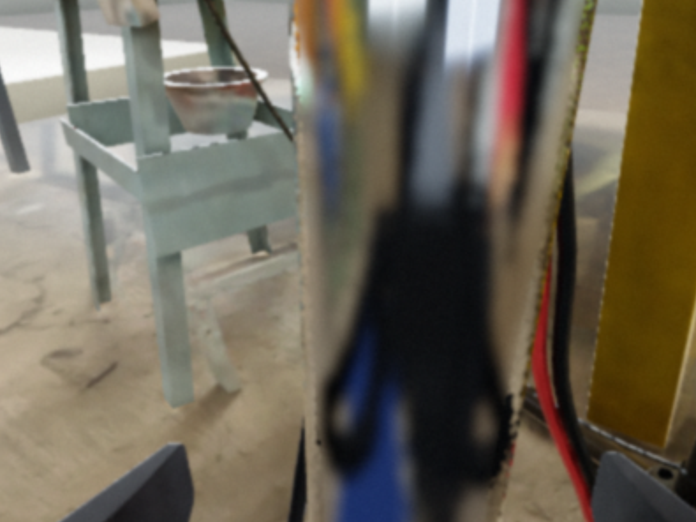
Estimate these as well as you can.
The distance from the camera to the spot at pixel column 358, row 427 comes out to 7.7 cm.
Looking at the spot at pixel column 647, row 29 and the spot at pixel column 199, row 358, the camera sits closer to the spot at pixel column 647, row 29.
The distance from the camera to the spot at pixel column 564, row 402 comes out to 22.2 cm.
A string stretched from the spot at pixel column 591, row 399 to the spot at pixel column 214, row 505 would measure 49.7 cm.
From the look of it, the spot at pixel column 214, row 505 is 67.6 cm from the camera.
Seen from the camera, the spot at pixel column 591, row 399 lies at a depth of 74.9 cm.
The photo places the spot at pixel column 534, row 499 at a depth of 65.5 cm.
